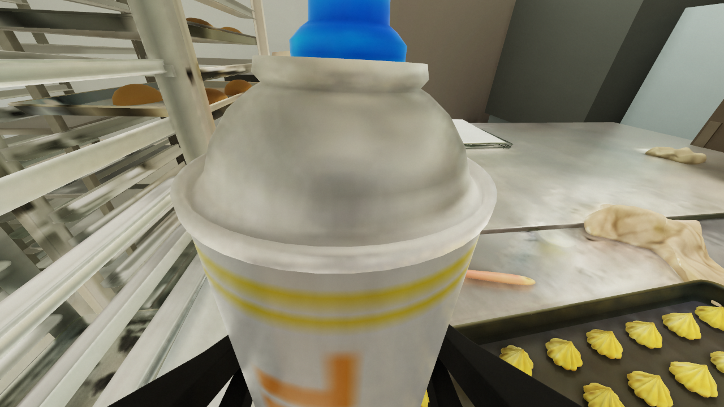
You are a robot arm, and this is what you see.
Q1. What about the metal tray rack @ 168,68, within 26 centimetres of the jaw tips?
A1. no

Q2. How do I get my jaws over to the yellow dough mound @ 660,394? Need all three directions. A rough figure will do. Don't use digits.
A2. thirty-two centimetres to the right / eighteen centimetres down / eight centimetres forward

